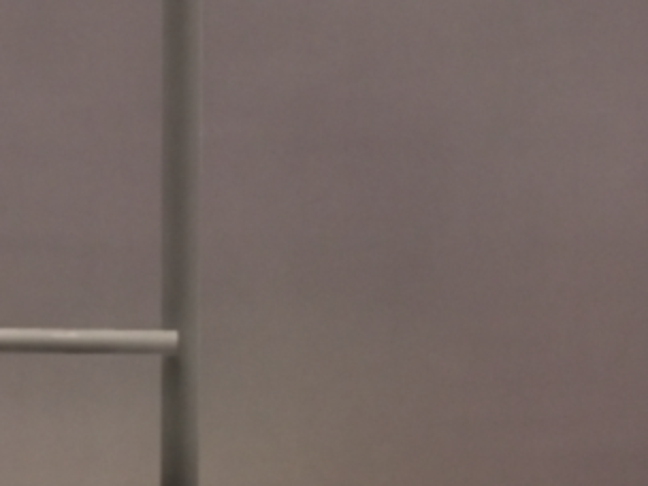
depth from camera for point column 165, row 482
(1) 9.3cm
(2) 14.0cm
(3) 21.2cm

(1)

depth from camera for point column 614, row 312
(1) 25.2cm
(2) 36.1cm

(2)

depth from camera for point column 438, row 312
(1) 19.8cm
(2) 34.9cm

(2)

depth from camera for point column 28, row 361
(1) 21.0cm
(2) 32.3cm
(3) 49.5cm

(2)

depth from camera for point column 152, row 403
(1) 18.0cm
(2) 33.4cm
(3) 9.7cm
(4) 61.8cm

(2)

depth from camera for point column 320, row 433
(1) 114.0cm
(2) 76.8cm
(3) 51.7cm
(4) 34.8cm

(4)

